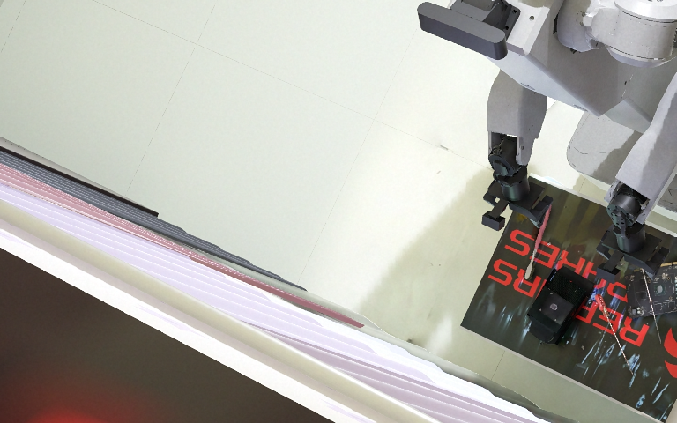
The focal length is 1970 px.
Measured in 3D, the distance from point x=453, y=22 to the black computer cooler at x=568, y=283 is 1.2 m.
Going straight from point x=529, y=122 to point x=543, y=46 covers 0.6 m.
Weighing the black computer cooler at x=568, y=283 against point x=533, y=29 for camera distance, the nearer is point x=533, y=29.
